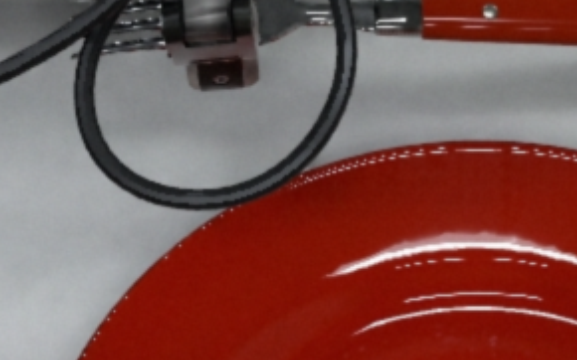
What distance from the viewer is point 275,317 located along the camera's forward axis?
1.226 metres

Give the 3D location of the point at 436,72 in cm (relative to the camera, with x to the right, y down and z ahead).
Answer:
(4.7, -3.4, 128.9)

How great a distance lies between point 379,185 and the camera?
1.241m

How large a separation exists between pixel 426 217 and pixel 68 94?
12.9cm

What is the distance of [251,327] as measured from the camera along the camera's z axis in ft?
4.014

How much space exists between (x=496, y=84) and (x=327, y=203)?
0.080 m

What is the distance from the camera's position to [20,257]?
1257mm

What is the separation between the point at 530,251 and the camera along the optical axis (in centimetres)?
123.4

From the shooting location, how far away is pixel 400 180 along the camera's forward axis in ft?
4.073

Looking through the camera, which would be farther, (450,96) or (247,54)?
(450,96)

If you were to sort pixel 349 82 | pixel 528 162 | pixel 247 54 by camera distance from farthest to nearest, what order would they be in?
pixel 528 162 → pixel 247 54 → pixel 349 82

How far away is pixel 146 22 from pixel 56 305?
93 mm

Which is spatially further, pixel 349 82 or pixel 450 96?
pixel 450 96

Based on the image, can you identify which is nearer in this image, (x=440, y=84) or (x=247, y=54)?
(x=247, y=54)

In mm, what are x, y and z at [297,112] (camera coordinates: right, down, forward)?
(3, -21, 1282)

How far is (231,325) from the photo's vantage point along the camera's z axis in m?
1.222

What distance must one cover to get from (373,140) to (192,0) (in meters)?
0.163

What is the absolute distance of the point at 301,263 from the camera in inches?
48.51

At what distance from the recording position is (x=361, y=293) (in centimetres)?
123.4

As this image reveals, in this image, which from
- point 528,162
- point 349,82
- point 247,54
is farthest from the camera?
point 528,162

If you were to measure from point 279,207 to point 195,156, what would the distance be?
0.160ft

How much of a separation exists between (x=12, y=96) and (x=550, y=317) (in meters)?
0.188

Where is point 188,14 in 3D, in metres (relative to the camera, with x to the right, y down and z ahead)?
(-0.028, -0.046, 1.125)
